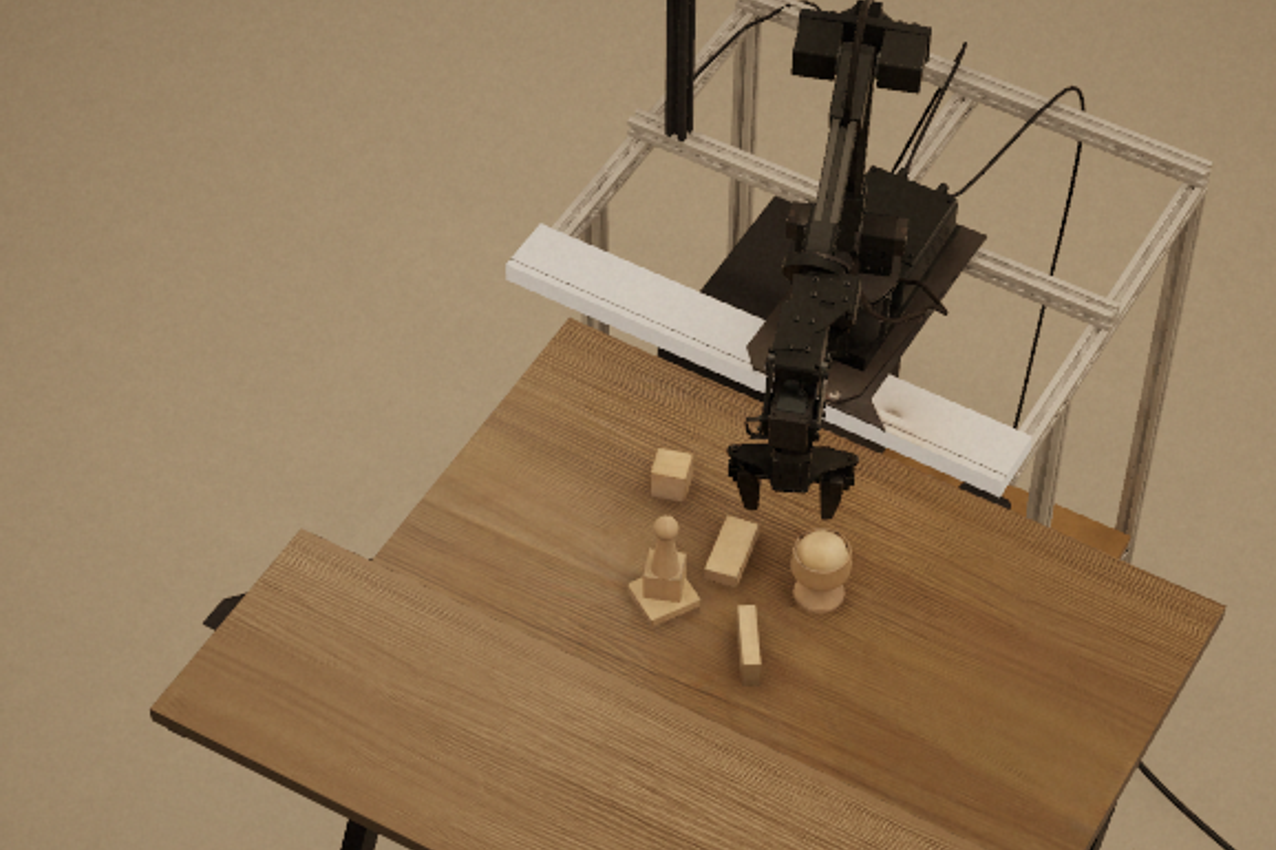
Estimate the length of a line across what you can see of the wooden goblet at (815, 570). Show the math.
Real size ≈ 4.6 cm
Edge pixels: (793, 570), (849, 570)
Size in pixels = 849 − 793 = 56 px
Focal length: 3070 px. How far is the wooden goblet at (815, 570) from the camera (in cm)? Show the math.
Depth = focal length × real size / size in pixels = 3070 × 4.6 / 56 = 252.2 cm
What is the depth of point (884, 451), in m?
3.333
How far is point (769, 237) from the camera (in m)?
3.125
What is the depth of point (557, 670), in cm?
230.4
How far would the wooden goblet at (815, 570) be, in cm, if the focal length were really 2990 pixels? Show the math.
Depth = focal length × real size / size in pixels = 2990 × 4.6 / 56 = 245.6 cm
